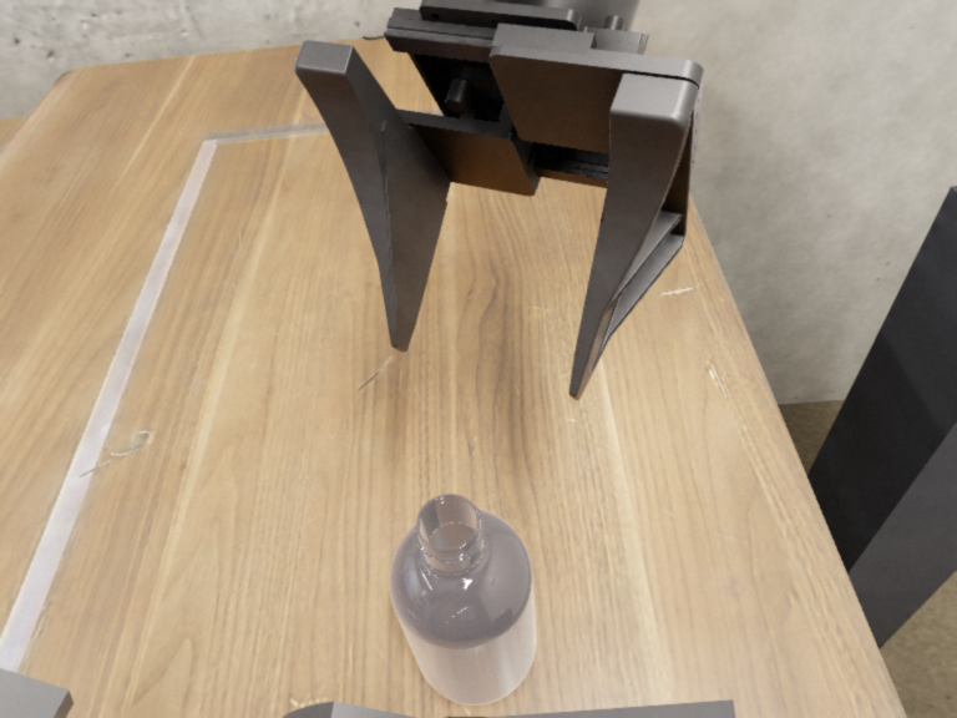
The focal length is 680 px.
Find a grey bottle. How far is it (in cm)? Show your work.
Pixel: (482, 607)
Edges: (395, 610), (533, 588)
Size in pixels = sqrt((533 - 395)**2 + (610 - 588)**2) = 140 px
Real size ~ 5.8 cm
Distance = focal length * real size / size in pixels = 680 * 5.8 / 140 = 28.2 cm
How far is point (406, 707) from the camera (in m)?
0.35
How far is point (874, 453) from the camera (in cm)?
76.5
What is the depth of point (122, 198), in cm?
69.5
